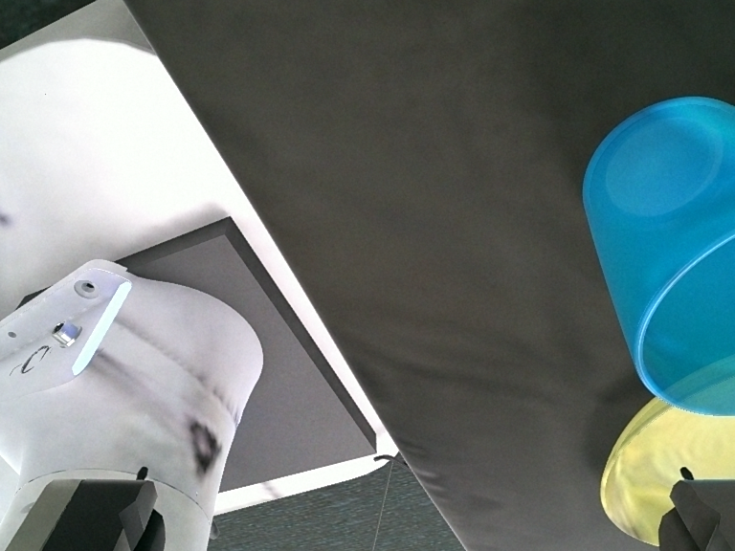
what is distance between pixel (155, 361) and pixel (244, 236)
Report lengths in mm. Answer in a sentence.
As the crow flies, pixel (155, 361) to pixel (244, 236) is 103 millimeters.
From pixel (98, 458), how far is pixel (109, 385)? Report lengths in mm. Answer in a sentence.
The straight-line distance between pixel (98, 458) and pixel (109, 385) is 46 millimeters.
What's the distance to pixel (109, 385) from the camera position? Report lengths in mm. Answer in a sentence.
Pixel (109, 385) sits 334 millimeters from the camera.
